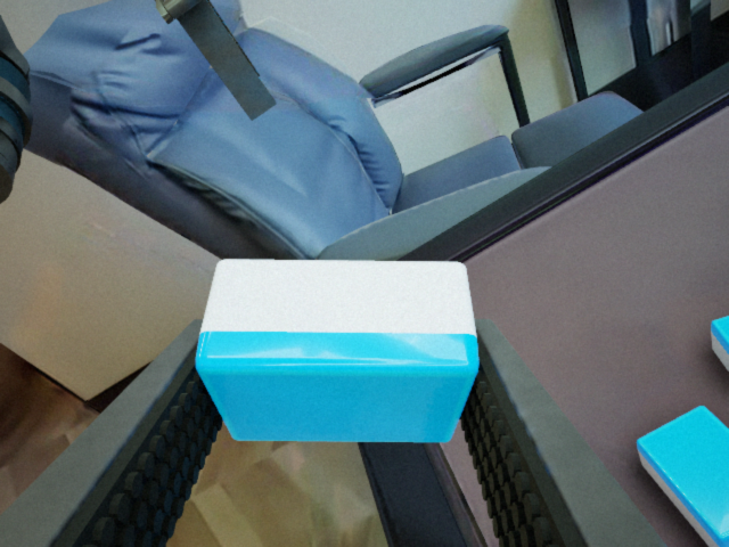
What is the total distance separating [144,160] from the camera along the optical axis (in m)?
0.60

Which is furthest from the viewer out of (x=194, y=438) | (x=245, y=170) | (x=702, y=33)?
(x=702, y=33)

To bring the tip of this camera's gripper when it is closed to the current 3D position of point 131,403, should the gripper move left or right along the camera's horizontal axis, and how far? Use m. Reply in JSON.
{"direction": "left", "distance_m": 0.031}

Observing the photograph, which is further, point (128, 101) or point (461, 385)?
point (128, 101)

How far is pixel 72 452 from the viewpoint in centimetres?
6.6

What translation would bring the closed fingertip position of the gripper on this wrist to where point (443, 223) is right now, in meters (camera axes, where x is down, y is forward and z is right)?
(-0.074, 0.437, 0.091)

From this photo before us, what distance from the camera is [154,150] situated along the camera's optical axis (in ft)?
2.02

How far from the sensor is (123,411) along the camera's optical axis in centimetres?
7.5

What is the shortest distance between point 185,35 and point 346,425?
899mm

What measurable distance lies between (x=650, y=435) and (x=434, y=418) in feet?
0.61

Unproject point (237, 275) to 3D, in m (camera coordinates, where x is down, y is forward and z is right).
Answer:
(0.000, 0.100, -0.025)

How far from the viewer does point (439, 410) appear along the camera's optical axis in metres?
0.10

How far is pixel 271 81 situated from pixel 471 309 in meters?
0.86

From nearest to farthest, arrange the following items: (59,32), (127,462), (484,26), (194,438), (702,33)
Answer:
(127,462) → (194,438) → (59,32) → (484,26) → (702,33)

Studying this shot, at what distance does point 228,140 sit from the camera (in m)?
0.72

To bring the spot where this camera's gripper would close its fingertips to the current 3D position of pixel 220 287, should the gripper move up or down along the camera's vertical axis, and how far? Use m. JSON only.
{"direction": "up", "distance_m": 0.017}

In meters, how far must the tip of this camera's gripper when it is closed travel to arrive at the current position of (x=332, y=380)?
0.02

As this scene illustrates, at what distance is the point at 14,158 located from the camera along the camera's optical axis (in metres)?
0.37

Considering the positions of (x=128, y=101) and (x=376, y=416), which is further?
(x=128, y=101)

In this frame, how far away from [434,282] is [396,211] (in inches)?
38.09

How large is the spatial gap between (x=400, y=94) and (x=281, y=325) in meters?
0.96

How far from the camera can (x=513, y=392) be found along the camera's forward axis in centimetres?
8.0

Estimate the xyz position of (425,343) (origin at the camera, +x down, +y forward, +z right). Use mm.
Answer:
(13, 91, 11)

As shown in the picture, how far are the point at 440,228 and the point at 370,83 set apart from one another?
56.7 cm

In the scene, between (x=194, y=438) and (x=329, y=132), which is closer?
(x=194, y=438)

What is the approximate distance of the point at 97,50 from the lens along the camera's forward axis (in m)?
0.72

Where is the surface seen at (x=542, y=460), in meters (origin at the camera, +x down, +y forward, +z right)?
(0.024, 0.065, 0.023)
